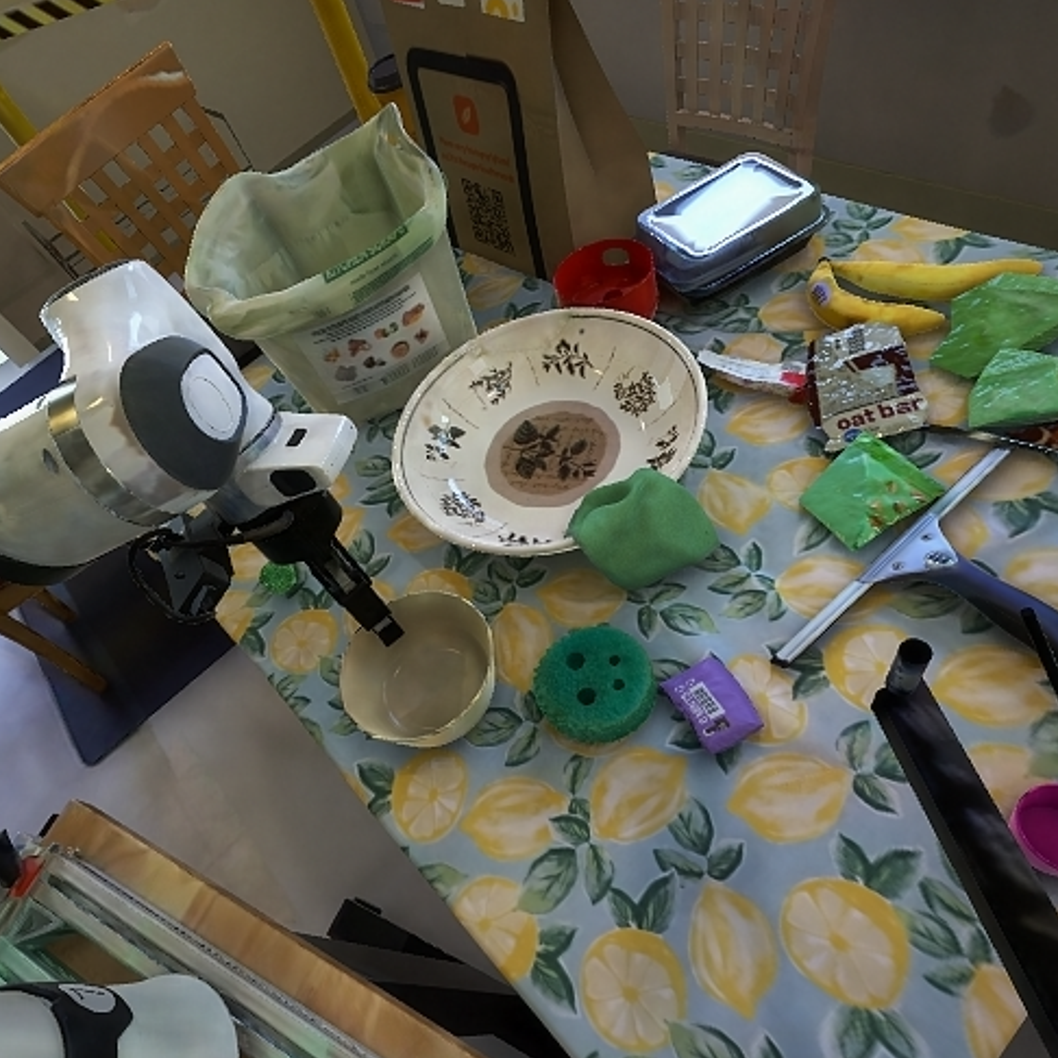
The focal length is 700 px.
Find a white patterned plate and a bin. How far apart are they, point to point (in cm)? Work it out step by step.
White patterned plate: pixel (575, 392), depth ≈ 80.8 cm
Bin: pixel (279, 242), depth ≈ 82.8 cm
Gap in the image plane ≈ 39.5 cm
Depth gap = 82.8 - 80.8 = 2.0 cm
Distance = sqrt(gap in the image plane^2 + depth gap^2) = sqrt(39.5^2 + 2.0^2) = 39.6 cm
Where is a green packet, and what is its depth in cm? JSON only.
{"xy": [1056, 312], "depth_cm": 66.9}
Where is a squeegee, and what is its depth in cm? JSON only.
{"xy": [998, 599], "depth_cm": 54.2}
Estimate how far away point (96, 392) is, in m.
0.377
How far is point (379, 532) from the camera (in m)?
0.796
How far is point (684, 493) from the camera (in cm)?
63.6
